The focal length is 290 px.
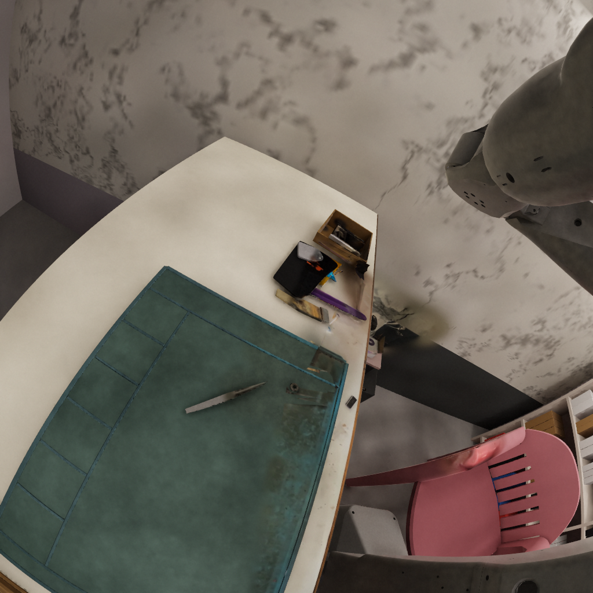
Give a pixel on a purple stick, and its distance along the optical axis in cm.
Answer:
(330, 299), 53.9 cm

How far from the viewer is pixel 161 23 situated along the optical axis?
54.6cm

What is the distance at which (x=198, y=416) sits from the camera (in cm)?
32.9

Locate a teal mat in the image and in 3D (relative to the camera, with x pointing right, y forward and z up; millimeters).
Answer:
[170,496], at (-143, 255, -226)

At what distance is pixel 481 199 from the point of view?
0.309m

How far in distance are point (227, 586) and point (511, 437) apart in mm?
1086

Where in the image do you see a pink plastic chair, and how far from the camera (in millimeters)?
(446, 524), 744 millimeters

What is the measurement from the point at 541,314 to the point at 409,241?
28.09 inches

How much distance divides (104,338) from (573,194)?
1.657ft

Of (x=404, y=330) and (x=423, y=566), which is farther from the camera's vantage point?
(x=404, y=330)

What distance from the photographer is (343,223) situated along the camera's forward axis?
2.242ft

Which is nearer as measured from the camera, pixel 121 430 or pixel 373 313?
pixel 121 430

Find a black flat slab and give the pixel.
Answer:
(293, 272)

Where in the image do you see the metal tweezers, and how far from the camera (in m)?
(221, 397), 0.350 m

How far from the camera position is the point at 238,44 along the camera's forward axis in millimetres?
590

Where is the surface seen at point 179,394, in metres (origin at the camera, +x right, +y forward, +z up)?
(-0.148, 0.335, -0.124)

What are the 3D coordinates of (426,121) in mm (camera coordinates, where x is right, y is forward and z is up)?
(352, 636, 472)

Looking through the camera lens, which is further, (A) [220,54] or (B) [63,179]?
(B) [63,179]

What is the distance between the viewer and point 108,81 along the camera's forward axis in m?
0.702

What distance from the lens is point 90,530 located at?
0.612 feet

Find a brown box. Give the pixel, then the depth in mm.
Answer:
(332, 223), 694 mm

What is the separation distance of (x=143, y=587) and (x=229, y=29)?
44.55 inches

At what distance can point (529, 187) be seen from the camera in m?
0.165
